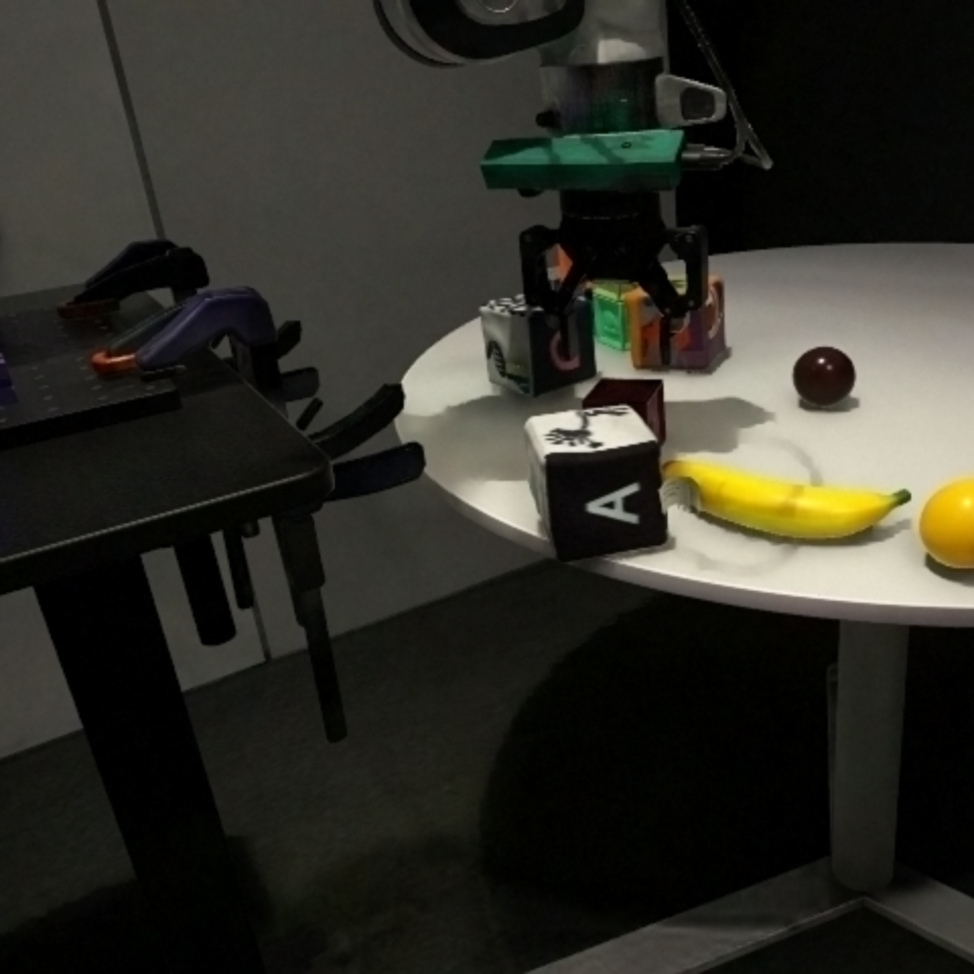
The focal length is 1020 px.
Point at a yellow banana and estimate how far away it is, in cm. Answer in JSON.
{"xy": [804, 512], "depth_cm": 66.4}
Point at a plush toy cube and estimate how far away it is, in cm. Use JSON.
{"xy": [611, 483], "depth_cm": 65.5}
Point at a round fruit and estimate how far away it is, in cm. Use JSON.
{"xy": [970, 508], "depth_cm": 60.4}
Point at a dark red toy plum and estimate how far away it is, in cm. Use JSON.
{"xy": [818, 386], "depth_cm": 87.6}
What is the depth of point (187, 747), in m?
0.80
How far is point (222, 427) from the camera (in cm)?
55.7
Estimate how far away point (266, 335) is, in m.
0.63
